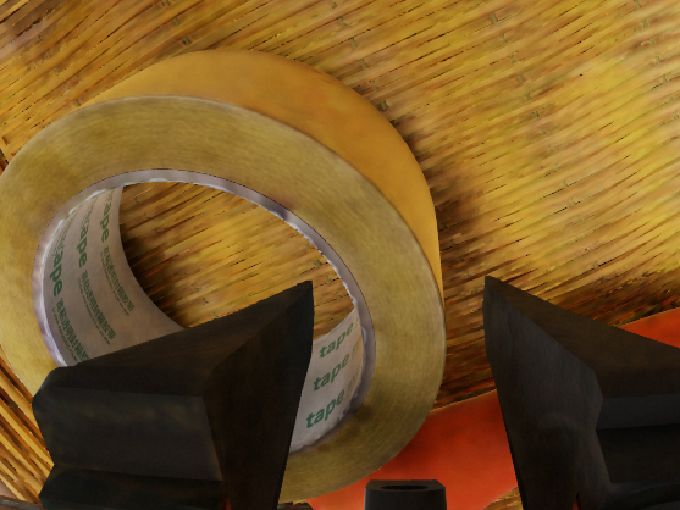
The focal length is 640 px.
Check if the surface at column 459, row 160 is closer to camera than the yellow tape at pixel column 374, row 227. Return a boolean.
False

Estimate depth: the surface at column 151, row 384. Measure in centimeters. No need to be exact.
9 centimeters

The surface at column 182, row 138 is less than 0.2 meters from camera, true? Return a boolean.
True

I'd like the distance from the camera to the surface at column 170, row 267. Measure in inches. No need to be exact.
7 inches

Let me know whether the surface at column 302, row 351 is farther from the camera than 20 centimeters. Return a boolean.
False

